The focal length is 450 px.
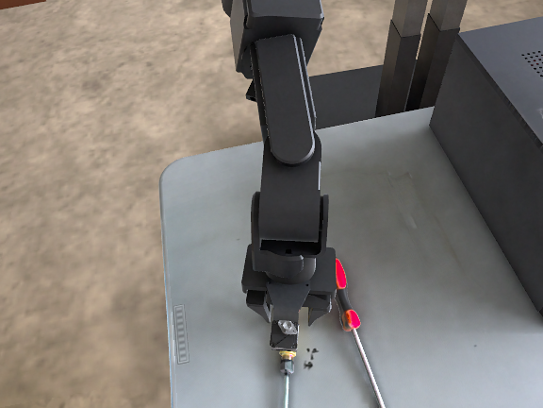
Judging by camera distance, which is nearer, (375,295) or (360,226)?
(375,295)

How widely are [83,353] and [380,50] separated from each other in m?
1.682

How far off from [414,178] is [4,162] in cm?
167.2

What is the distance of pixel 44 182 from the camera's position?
1.678 meters

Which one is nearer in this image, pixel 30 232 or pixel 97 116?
pixel 30 232

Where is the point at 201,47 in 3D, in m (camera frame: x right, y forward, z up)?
(-0.333, 2.114, 0.737)

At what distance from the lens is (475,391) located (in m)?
0.519

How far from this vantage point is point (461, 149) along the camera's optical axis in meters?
0.671

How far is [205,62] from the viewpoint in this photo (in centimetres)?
204.4

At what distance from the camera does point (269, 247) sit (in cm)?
45.9

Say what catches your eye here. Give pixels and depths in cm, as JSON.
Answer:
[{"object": "yellow screwdriver", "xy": [288, 363], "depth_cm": 53.3}]

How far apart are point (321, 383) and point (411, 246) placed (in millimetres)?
226

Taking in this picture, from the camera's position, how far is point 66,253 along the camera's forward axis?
1488 millimetres

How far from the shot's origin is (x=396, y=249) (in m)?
0.630

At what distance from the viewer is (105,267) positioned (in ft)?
4.754

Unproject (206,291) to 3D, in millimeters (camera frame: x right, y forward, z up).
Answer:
(-88, 610, -119)

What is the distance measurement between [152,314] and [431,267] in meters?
0.967

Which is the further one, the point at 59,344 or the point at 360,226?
the point at 59,344
